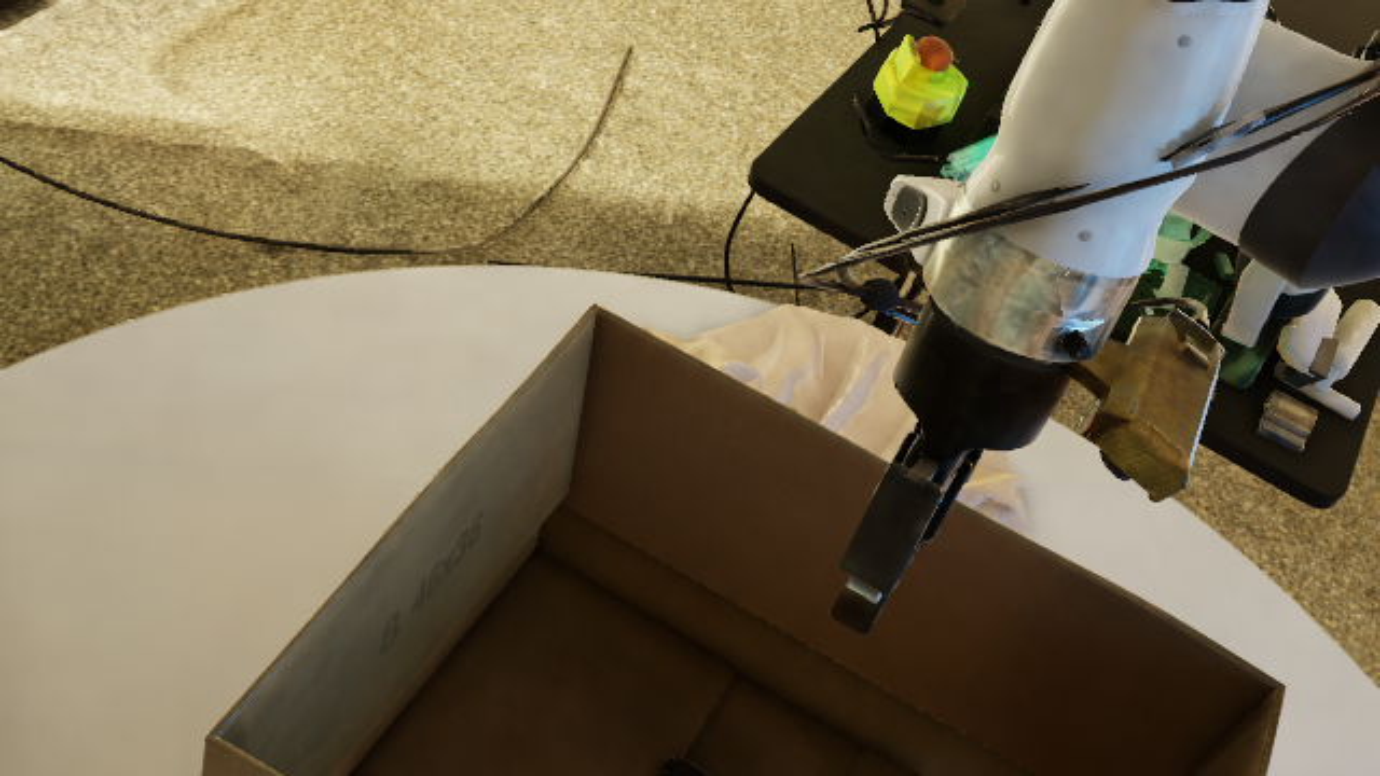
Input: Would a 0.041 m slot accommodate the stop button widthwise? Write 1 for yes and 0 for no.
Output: 0
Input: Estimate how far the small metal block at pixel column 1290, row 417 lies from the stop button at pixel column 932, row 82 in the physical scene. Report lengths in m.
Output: around 0.46 m
